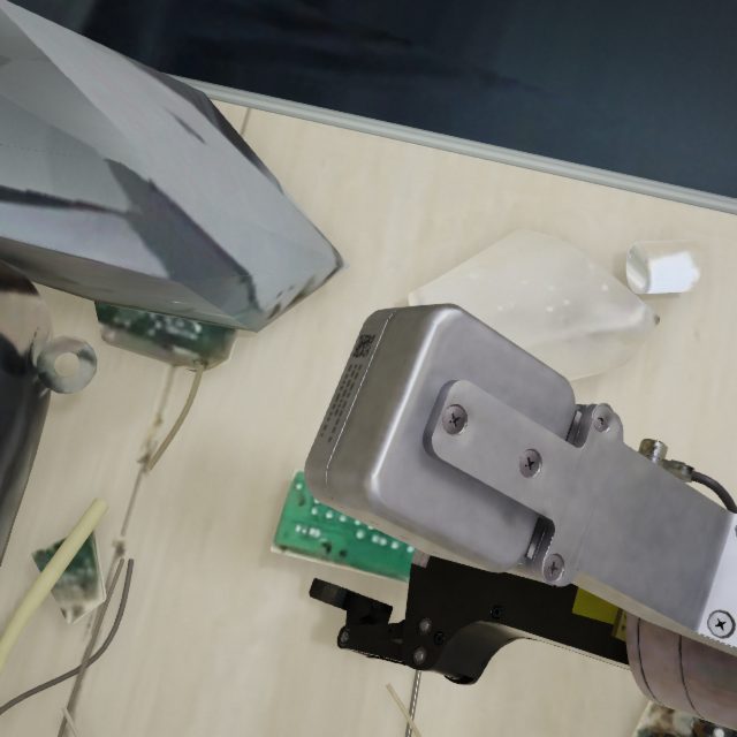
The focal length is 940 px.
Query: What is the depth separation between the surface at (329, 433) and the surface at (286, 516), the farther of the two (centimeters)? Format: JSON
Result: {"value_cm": 22.3}
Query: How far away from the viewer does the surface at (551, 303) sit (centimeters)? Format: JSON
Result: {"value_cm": 41.3}
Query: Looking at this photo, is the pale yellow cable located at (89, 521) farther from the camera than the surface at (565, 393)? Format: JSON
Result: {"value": true}
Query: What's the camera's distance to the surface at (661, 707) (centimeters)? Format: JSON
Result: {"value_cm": 38.5}
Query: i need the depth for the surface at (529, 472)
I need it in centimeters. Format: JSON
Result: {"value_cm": 17.8}
